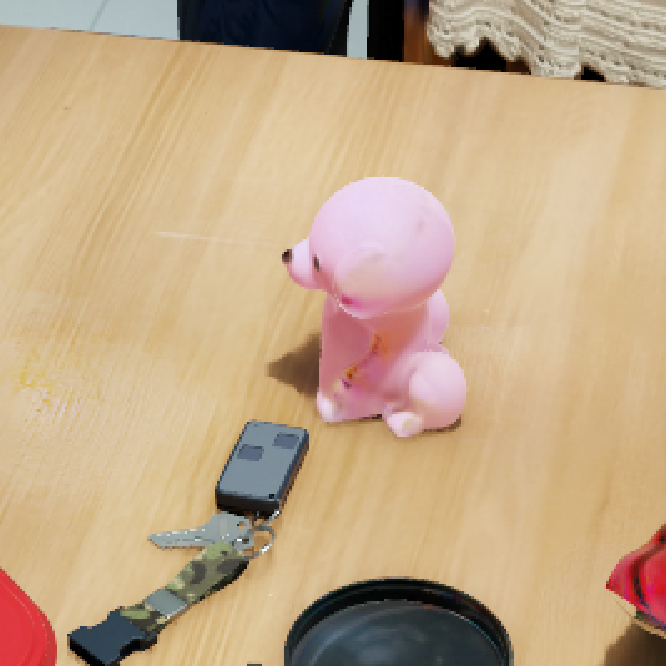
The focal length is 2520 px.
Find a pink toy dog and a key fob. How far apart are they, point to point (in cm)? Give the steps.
Pink toy dog: pixel (400, 352), depth ≈ 121.6 cm
Key fob: pixel (240, 485), depth ≈ 119.2 cm
Gap across the image ≈ 10.2 cm
Depth gap = 121.6 − 119.2 = 2.4 cm
Straight-line distance = √(gap across the image² + depth gap²) = √(10.2² + 2.4²) = 10.5 cm
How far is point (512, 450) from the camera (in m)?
1.217
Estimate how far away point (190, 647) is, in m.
1.131
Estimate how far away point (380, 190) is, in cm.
119.1
